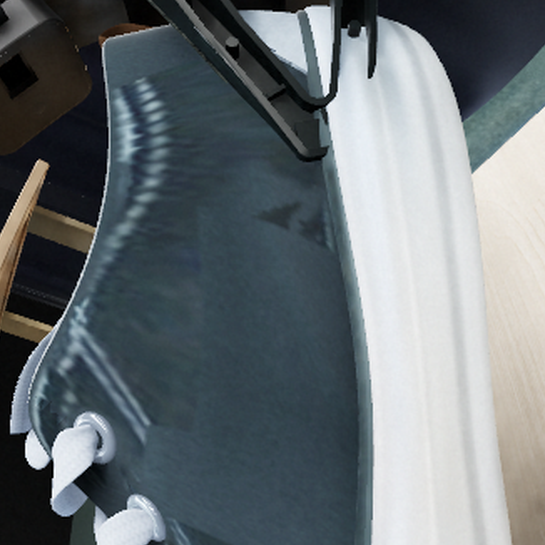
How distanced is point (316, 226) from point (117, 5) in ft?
0.42

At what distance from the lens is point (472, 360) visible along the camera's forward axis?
0.274ft

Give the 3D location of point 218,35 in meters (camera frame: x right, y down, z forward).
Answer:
(-0.011, -0.051, 0.101)

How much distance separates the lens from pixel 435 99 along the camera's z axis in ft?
0.31

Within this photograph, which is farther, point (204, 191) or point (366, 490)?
point (204, 191)

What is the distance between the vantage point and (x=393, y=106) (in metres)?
0.09

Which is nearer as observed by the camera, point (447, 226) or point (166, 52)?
point (447, 226)

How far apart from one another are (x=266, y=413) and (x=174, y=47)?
0.277 feet

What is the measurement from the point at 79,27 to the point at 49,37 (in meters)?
0.04

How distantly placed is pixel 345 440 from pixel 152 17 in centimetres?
13.0

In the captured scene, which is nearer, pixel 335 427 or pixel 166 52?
pixel 335 427

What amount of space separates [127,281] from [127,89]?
0.153ft

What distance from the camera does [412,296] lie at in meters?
0.08

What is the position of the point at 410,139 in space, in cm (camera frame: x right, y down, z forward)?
(2.6, -2.5, 9.1)

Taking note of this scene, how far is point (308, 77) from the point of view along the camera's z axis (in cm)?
9.8

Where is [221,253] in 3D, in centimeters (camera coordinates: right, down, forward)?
(-0.9, -0.3, 8.6)

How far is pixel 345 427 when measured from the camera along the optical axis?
0.07 m

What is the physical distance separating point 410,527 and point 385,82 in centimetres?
8.0

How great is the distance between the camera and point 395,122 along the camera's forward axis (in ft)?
0.30

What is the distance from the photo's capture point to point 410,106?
0.306 feet

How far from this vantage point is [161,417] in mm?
82
